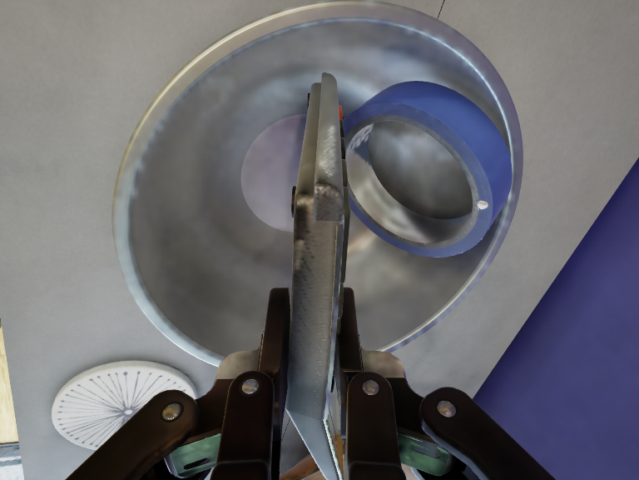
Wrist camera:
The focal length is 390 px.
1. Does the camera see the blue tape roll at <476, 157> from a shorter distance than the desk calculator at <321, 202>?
no
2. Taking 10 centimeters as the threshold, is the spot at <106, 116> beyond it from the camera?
yes
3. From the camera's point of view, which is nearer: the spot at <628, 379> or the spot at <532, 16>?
the spot at <532, 16>
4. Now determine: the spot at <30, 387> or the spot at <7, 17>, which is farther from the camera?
the spot at <30, 387>
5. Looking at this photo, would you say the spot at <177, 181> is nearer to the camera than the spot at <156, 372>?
yes
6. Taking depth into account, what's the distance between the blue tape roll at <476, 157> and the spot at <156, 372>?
around 26.4 centimeters
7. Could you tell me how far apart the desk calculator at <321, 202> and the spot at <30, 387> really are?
around 30.7 centimeters
